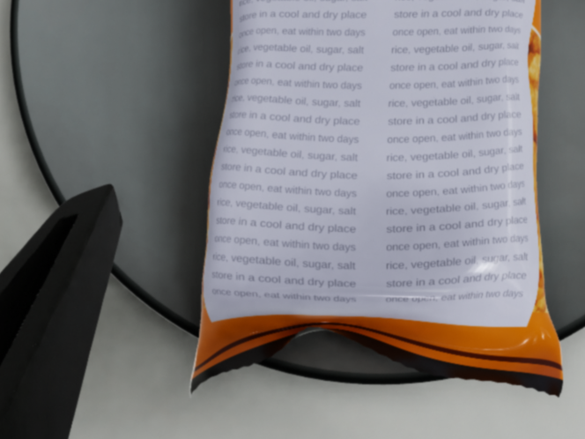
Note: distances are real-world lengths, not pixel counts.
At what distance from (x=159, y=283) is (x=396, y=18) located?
3.91 inches

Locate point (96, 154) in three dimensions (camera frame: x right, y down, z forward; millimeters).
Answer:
(-60, -20, 218)

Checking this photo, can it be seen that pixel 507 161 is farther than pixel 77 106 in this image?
No

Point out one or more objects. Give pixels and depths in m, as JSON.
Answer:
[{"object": "snack packet", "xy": [333, 183], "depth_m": 0.176}]

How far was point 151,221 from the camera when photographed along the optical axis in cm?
21.4

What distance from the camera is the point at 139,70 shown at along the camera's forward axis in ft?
0.750

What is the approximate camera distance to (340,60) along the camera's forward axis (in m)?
0.181

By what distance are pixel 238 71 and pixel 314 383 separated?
9.8cm

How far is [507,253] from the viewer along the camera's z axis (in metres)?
0.173

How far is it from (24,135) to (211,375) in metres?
0.111

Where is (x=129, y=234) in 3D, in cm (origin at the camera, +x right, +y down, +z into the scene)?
(-4.9, 0.4, 21.0)

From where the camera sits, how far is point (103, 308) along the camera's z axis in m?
0.225

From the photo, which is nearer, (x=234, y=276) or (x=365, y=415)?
(x=234, y=276)

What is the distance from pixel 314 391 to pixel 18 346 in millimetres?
139

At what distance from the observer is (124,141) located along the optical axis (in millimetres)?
221

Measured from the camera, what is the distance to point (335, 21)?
0.182 metres

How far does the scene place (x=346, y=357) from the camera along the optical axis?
19.9 centimetres

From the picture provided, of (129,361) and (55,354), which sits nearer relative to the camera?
(55,354)
